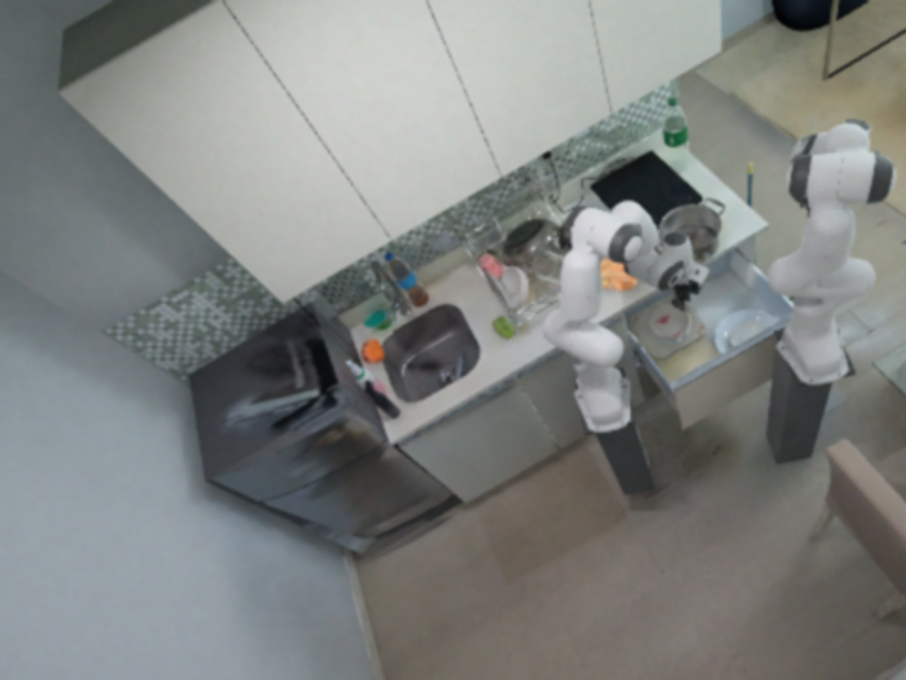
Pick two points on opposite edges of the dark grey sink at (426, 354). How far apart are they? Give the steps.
Actual span ≈ 40.1 cm
Edges: (389, 376), (471, 329)
Apparent span = √((471 − 389)² + (376 − 329)²) = 95 px
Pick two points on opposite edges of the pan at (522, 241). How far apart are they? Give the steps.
Actual span ≈ 22.2 cm
Edges: (502, 246), (558, 235)
Apparent span = √((558 − 502)² + (246 − 235)²) = 57 px
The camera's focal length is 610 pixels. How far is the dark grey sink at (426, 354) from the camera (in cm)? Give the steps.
Distance from the camera = focal length × actual span ÷ apparent span = 610 × 40.1 ÷ 95 = 257.5 cm
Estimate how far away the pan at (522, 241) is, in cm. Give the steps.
Distance from the camera = focal length × actual span ÷ apparent span = 610 × 22.2 ÷ 57 = 237.6 cm
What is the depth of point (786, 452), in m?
2.501
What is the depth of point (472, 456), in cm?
254.7
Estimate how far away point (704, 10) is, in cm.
176.1
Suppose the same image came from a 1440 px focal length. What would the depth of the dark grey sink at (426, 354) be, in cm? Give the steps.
Distance from the camera = focal length × actual span ÷ apparent span = 1440 × 40.1 ÷ 95 = 607.8 cm
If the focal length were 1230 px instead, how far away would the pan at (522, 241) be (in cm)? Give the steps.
Distance from the camera = focal length × actual span ÷ apparent span = 1230 × 22.2 ÷ 57 = 479.1 cm
